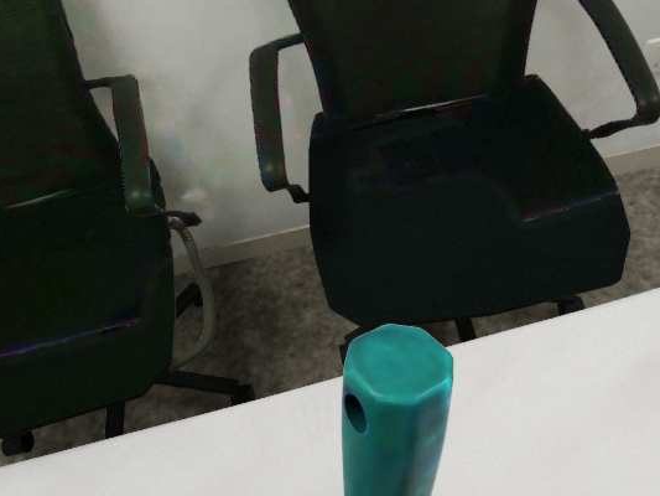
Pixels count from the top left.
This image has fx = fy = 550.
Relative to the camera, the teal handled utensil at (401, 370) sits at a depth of 0.113 m.
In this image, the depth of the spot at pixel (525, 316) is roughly 1.318 m.
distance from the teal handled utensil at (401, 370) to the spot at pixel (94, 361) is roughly 0.893 m
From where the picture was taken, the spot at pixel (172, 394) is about 1.351 m away.
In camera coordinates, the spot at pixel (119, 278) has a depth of 1.005 m.
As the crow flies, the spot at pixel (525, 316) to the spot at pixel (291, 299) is 0.595 m.
